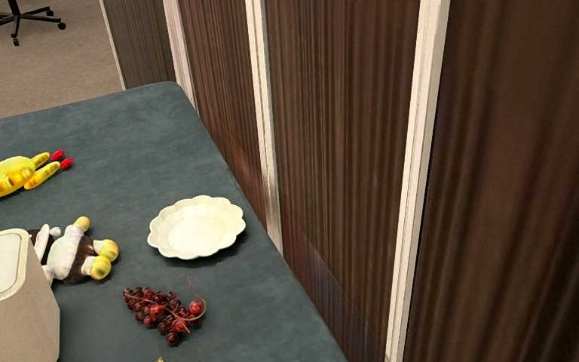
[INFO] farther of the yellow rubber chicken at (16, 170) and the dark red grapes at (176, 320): The yellow rubber chicken
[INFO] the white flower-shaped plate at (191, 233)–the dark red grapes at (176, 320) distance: 22.4 cm
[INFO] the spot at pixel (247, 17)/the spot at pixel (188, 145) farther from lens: The spot at pixel (188, 145)
